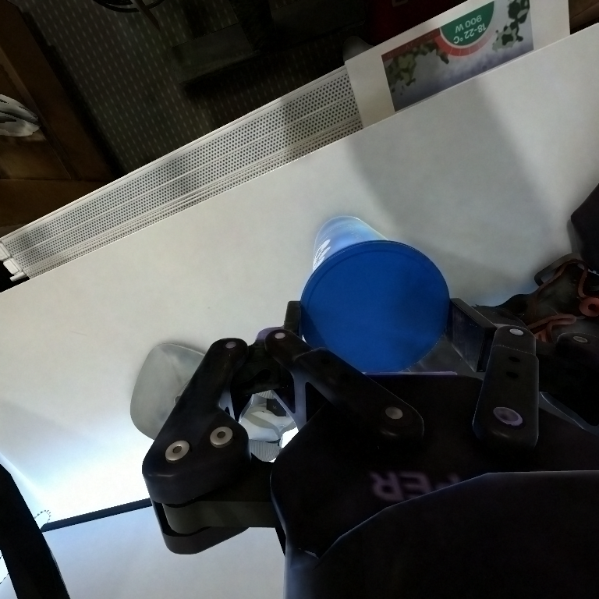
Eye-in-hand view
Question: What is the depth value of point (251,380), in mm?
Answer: around 110 mm

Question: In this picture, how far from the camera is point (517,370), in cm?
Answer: around 8.1 cm

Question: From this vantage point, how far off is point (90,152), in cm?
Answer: around 93.0 cm

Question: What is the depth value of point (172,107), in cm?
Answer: around 100.4 cm

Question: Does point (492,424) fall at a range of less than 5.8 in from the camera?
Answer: yes

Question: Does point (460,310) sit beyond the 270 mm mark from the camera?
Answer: no

